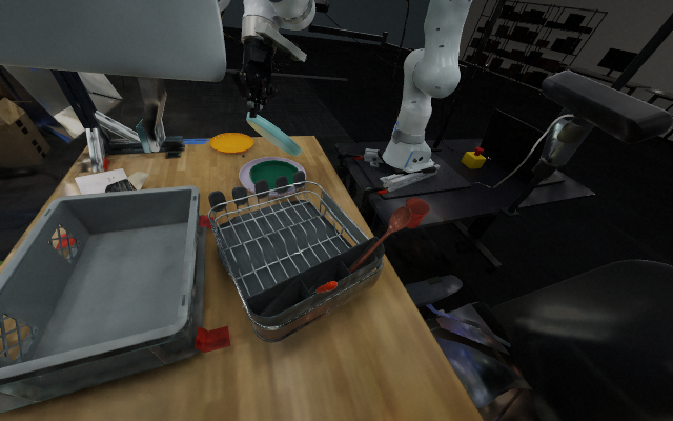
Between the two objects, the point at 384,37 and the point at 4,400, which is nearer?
the point at 4,400

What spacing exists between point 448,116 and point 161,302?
4.113ft

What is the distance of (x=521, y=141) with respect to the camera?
1119 mm

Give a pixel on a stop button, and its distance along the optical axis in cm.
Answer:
(471, 157), 117.6 cm

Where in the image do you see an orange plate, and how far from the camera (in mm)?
(225,139), 1073 mm

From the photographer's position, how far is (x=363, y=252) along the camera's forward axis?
1.857ft

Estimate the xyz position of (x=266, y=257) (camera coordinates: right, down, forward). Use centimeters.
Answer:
(-18.1, 12.1, 62.2)

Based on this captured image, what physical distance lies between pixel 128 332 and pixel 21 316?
0.16m

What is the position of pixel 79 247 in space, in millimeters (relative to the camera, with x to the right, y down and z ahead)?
(-622, 90, 582)

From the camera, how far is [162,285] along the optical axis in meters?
0.56

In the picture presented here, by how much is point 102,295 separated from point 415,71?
3.359 feet

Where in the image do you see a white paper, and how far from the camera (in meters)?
(98, 184), 0.748 meters

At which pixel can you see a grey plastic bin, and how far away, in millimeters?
(116, 301), 520 millimeters

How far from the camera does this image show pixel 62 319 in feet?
1.58

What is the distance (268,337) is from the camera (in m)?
0.44

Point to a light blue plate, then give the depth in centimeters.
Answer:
[266,131], 63.8 centimeters

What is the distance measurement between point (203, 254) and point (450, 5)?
0.93 m

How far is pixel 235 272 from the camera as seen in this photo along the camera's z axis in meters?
0.58

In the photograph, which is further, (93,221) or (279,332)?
(93,221)

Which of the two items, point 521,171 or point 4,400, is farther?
point 521,171

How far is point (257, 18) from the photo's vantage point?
0.58m

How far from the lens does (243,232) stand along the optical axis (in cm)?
68.2

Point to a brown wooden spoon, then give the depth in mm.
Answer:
(402, 214), 544 mm
